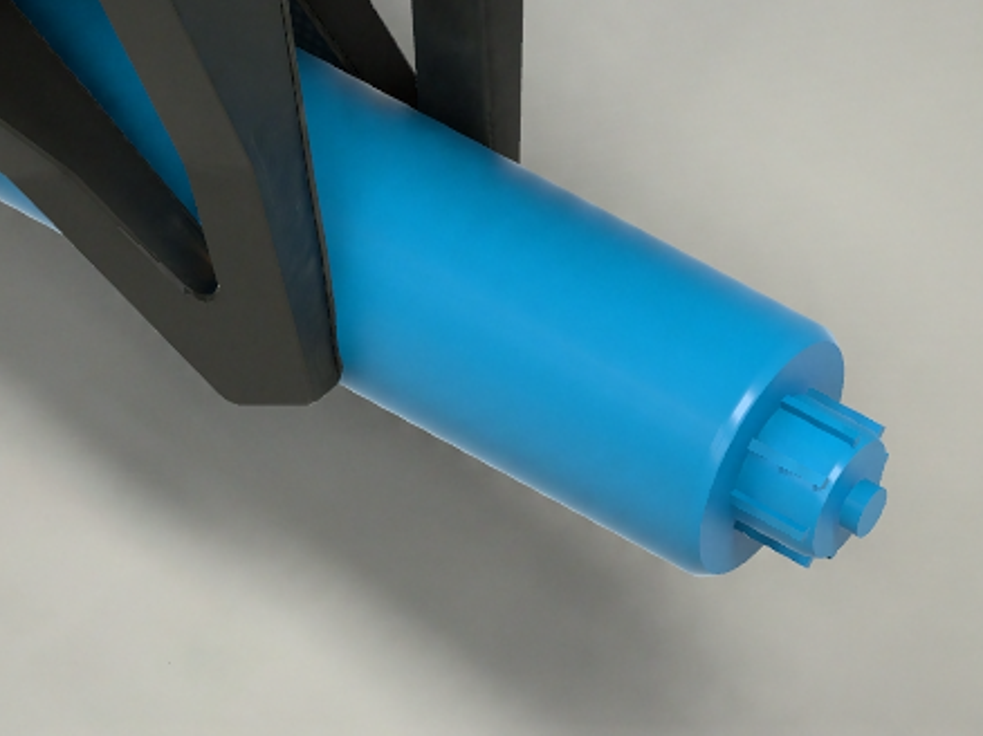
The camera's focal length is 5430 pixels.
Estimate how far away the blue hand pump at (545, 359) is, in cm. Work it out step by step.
Real size ≈ 2.9 cm
Endpoints: (489, 466), (621, 217)
Apparent size = sqrt((621 - 489)^2 + (466 - 217)^2) = 282 px
Depth = focal length * real size / apparent size = 5430 * 2.9 / 282 = 55.8 cm
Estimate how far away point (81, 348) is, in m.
0.62
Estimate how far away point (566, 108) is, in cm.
65.0
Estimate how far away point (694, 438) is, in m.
0.55
